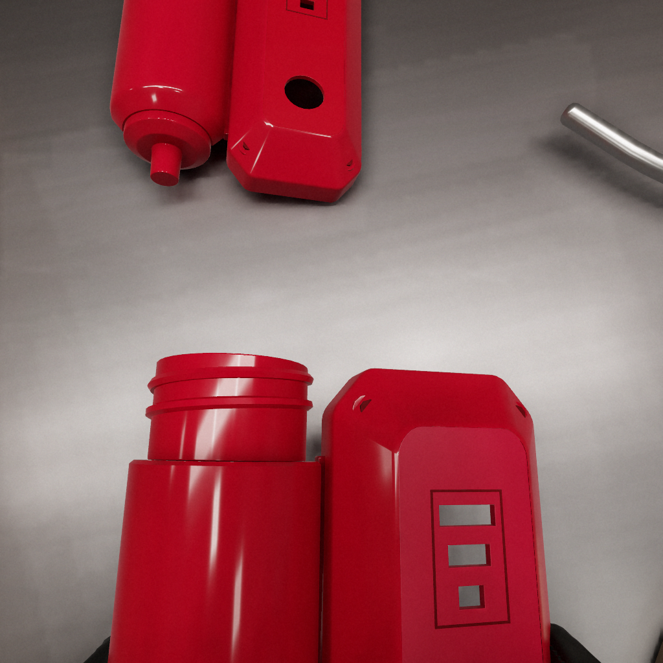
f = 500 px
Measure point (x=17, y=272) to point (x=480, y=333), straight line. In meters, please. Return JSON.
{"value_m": 0.142}
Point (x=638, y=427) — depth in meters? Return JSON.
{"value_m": 0.143}
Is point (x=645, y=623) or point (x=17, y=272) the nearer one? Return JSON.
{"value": "point (x=645, y=623)"}
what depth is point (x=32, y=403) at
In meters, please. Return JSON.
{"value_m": 0.143}
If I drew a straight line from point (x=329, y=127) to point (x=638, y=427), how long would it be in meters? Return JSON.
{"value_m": 0.124}
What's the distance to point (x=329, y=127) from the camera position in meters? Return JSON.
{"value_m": 0.142}
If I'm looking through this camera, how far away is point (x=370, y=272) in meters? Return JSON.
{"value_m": 0.154}
